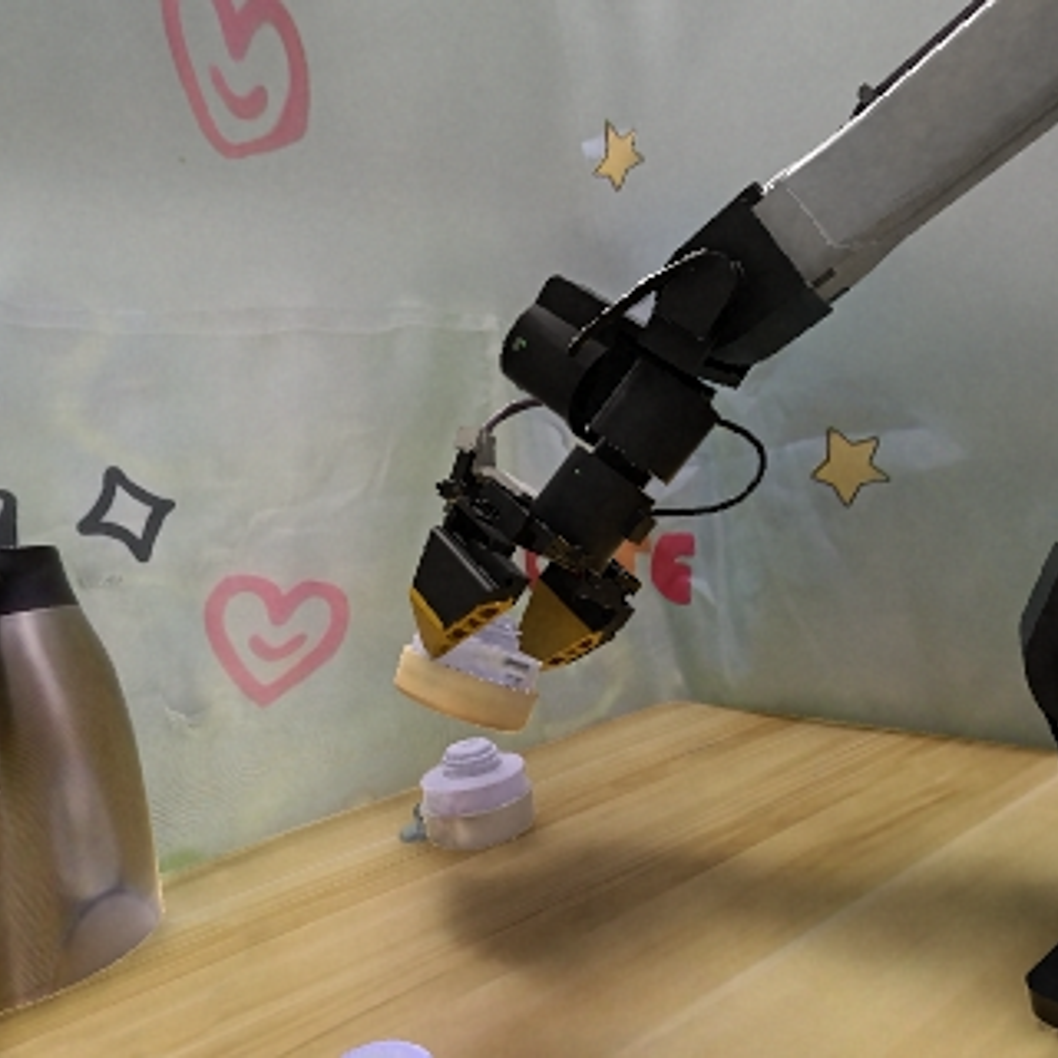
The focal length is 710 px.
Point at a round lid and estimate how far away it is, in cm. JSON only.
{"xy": [487, 801], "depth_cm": 50.1}
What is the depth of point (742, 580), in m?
0.675
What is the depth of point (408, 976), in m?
0.361
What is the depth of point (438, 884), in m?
0.459
